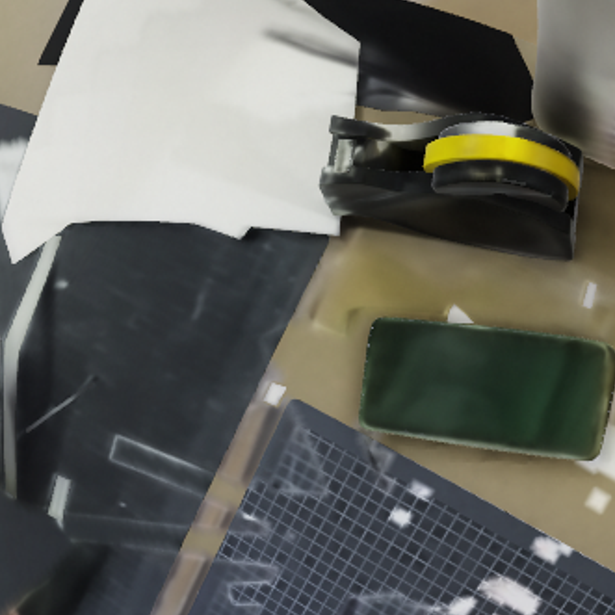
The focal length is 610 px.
Could you figure out which of the spot at pixel (482, 28) and the large white offcut at (188, 82) is farther away? Answer: Looks like the large white offcut at (188, 82).
In this photo, does the dark smartphone at (472, 391) lie less than 18 centimeters from the point the shot was taken from? True or false? Answer: False
Find the distance between the spot at pixel (222, 28) and the camera. [cm] Answer: Roughly 46.6 centimeters from the viewpoint.
Is it more than 16 centimeters from the camera to the spot at pixel (389, 151)? True or false? Answer: True
Find the distance between the spot at pixel (374, 13) and the camera. [cm] Answer: I'd say 43.1 centimeters.
The spot at pixel (506, 171) and the spot at pixel (389, 179): which one is nearer to the camera? Answer: The spot at pixel (506, 171) sits closer.
